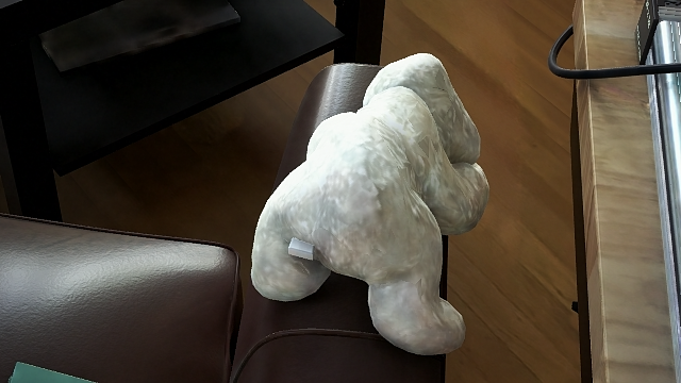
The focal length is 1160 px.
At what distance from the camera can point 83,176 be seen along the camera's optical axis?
1.654m

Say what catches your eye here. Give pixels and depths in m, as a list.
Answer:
- white teddy bear (397, 201): 0.654 m

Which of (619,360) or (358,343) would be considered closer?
(619,360)

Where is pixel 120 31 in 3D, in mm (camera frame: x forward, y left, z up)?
(1550, 293, 214)

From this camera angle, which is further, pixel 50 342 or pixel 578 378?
pixel 578 378

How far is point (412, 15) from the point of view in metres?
1.948

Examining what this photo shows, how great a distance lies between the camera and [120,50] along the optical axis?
4.997 ft

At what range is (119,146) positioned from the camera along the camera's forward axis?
4.689ft

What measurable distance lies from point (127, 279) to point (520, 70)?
3.511 feet

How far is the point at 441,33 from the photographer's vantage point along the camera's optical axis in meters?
1.918

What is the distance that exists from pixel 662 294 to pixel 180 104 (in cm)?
94.9

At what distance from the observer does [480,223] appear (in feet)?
5.339

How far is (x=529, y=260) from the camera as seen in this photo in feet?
5.201

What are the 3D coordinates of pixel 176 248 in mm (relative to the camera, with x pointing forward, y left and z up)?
(972, 138, -48)

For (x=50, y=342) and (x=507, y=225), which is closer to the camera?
(x=50, y=342)

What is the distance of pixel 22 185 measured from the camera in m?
1.349

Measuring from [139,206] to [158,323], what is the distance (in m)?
0.729

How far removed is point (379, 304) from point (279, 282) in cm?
6.1
